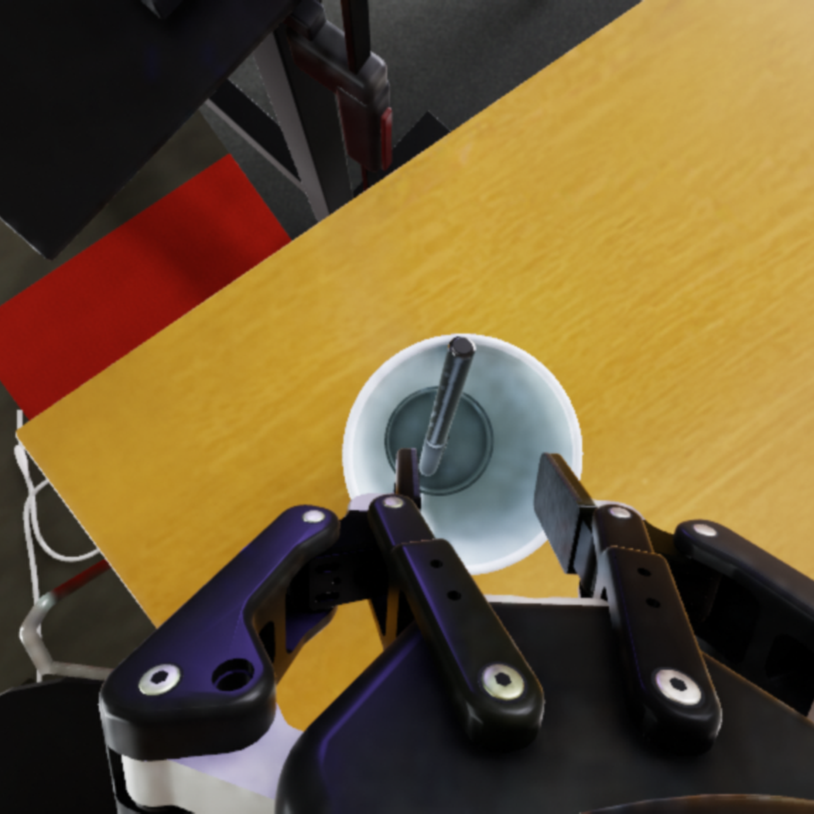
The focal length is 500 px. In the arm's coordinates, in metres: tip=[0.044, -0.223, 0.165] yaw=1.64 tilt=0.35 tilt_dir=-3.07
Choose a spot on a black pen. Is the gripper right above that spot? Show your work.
Black pen: pixel (457, 346)
Going straight down, the gripper lands at: (442, 451)
Error right in the picture ≈ -0.006 m, ignoring height (the point only appears right of the landing spot because of the viewpoint)
Error up in the picture ≈ 0.047 m
Picture right, in the arm's axes = (cos(yaw), sin(yaw)) = (cos(1.64), sin(1.64)) = (-0.069, 0.998)
Picture up, in the arm's axes = (-sin(yaw), cos(yaw)) = (-0.998, -0.069)
Move = error right * picture right + error up * picture up = -0.006 * (-0.069, 0.998) + 0.047 * (-0.998, -0.069) = (-0.046, -0.009) m
Target = tip + move = (0.044, -0.223) + (-0.046, -0.009) = (-0.002, -0.232) m
Length of the move = sqrt((-0.046)^2 + (-0.009)^2) = 0.047 m
Lined up (within 0.02 m)? 0.047 >= 0.02, so no
